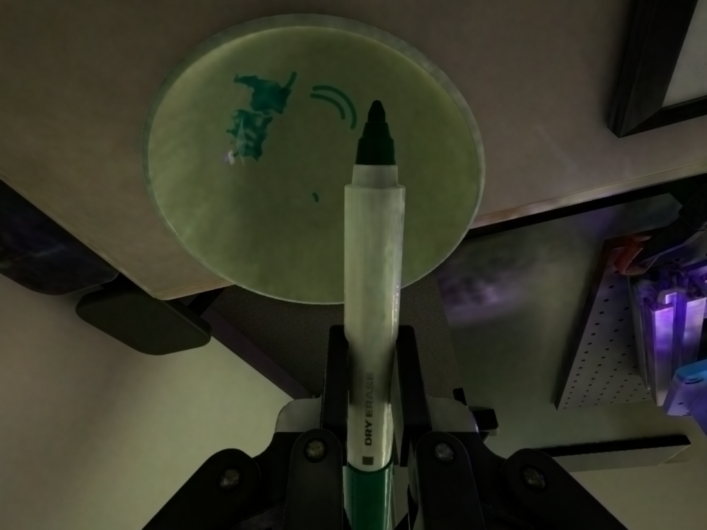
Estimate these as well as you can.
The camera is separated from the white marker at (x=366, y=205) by 91mm.
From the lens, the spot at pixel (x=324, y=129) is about 201mm away.
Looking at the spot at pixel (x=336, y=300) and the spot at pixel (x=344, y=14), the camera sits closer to the spot at pixel (x=344, y=14).
